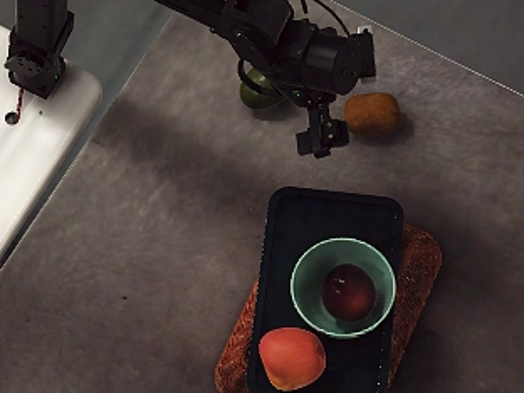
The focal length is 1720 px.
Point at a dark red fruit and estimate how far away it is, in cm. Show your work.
Pixel: (355, 296)
Edges: (349, 264), (349, 322)
Size in the image = 322 - 264 = 58 px
True size: about 6.7 cm
Depth = focal length * true size / size in the image = 1720 * 6.7 / 58 = 198.7 cm
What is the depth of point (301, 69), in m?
1.83
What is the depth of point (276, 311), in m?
2.03
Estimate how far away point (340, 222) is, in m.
2.07
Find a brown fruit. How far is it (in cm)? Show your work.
Pixel: (380, 104)
Edges: (344, 114), (401, 114)
Size in the image = 401 - 344 = 57 px
True size: about 7.1 cm
Depth = focal length * true size / size in the image = 1720 * 7.1 / 57 = 214.2 cm
